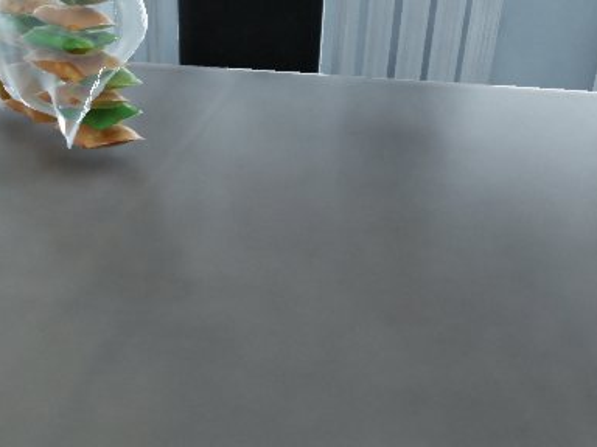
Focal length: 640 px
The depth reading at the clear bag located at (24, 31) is 27.7 cm.
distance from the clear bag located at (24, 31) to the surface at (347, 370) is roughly 21.0 cm
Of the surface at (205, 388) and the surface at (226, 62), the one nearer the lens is the surface at (205, 388).
